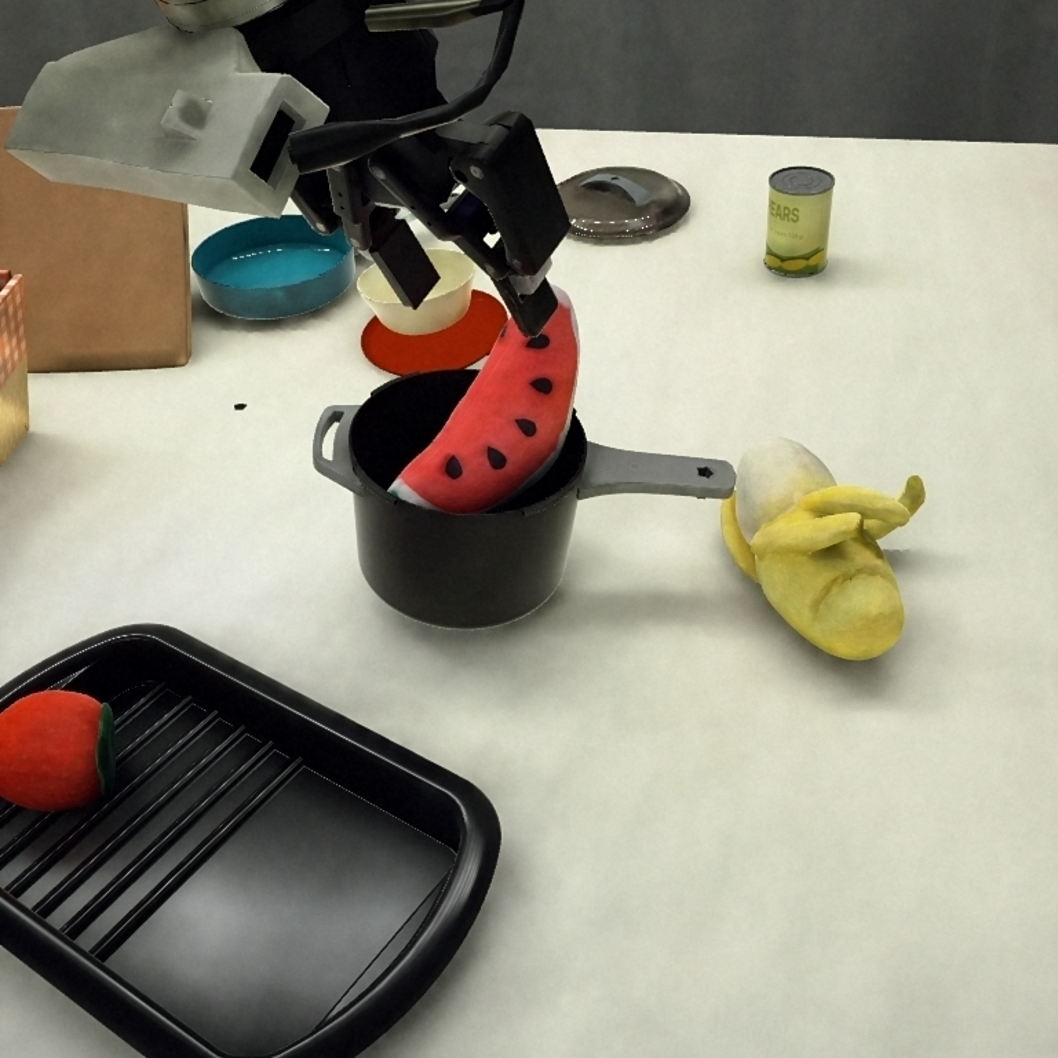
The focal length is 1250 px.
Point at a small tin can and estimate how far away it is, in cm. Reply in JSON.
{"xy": [805, 240], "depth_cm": 84.1}
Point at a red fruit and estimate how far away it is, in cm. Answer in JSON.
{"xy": [46, 726], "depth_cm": 52.1}
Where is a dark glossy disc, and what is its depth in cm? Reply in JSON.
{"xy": [593, 193], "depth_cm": 95.0}
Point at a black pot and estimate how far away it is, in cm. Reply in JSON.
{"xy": [535, 543], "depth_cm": 57.7}
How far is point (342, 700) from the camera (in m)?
0.588
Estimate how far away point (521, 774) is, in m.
0.547
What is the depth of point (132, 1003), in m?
0.439
